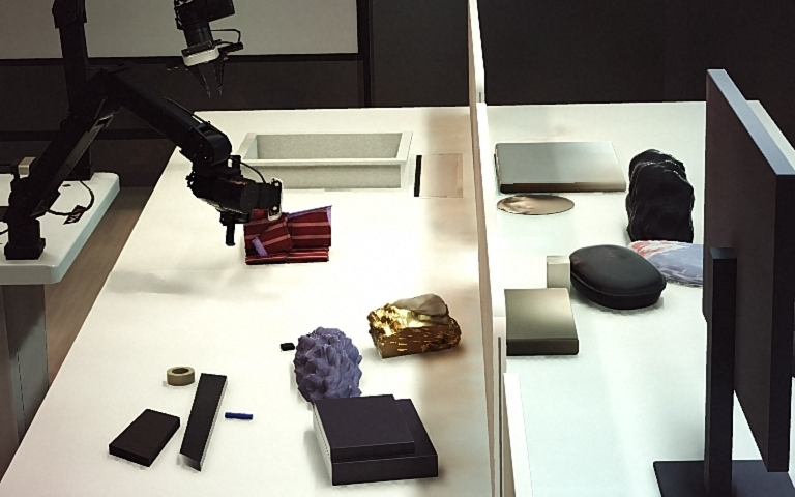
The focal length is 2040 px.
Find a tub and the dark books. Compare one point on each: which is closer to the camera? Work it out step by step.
Tub: pixel (330, 154), depth ≈ 458.5 cm
Dark books: pixel (361, 457), depth ≈ 279.6 cm
Depths: 279.6 < 458.5
Closer: dark books
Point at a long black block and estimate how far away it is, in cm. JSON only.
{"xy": [213, 396], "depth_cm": 310.2}
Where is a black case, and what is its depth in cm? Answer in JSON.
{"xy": [624, 282], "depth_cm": 349.2}
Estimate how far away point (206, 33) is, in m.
4.364
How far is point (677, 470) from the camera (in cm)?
278.9
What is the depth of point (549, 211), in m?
4.113
